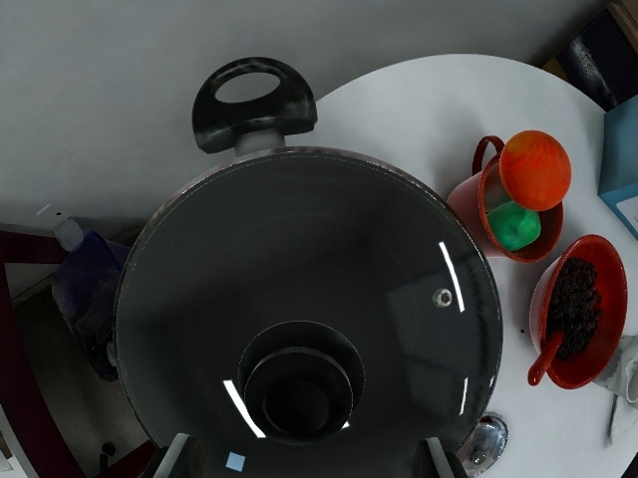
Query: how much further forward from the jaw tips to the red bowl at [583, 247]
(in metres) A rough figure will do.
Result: 0.14
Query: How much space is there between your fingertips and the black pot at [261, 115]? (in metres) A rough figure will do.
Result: 0.17
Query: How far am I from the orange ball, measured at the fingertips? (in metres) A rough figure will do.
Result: 0.20
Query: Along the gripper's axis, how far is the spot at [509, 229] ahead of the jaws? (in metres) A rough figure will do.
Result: 0.10
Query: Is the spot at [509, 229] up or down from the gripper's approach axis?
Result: up
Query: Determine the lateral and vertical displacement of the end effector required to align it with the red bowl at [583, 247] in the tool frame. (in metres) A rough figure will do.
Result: right 0.29 and up 0.05
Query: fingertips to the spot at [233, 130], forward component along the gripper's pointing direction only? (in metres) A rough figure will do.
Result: 0.09
